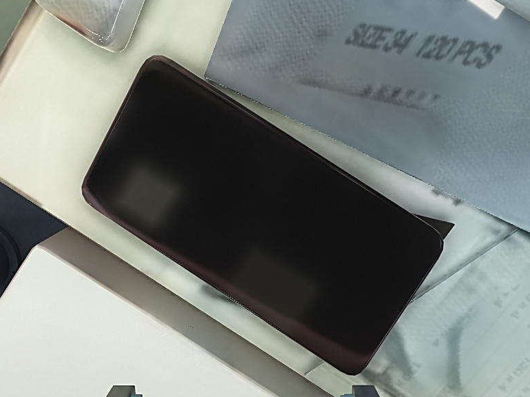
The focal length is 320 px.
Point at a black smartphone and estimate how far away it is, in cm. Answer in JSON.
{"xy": [354, 287], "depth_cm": 14.3}
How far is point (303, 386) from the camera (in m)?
0.165
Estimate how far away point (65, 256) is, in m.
0.140
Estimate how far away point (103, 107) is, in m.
0.145
